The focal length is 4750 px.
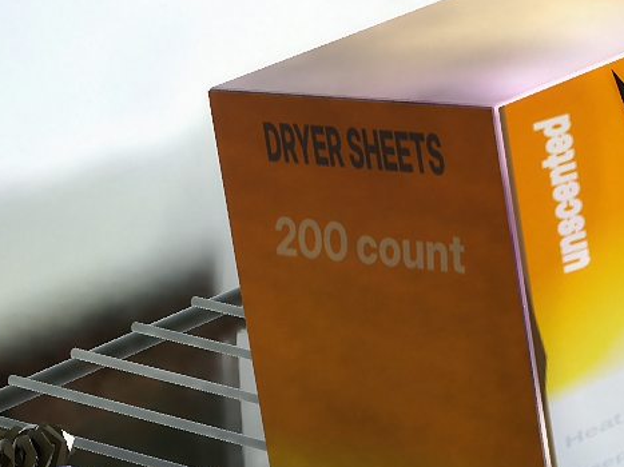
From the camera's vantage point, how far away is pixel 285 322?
119.4 cm

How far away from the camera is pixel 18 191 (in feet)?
4.580

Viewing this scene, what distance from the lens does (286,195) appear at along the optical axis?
117.9cm

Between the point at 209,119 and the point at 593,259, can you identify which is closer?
the point at 593,259

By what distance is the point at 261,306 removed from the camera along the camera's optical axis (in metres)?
1.199

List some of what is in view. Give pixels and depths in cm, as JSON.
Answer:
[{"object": "orange box", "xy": [604, 198], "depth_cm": 114.1}]

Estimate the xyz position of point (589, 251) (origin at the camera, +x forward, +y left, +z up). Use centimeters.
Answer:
(114.0, -6.7, -0.4)

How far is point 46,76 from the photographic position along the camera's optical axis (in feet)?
4.580

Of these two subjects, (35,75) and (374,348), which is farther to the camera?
(35,75)

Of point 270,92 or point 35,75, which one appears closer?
point 270,92

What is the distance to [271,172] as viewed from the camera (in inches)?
46.47

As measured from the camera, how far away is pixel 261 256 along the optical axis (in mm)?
1193

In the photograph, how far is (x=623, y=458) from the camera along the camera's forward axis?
1.156 metres

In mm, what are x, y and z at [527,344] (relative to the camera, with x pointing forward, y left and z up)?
(1131, -51, -27)

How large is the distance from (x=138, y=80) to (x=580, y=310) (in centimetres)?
31.5

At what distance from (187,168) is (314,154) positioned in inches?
11.25

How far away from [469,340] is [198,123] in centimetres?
31.8

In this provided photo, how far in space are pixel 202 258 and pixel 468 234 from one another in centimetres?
33.6
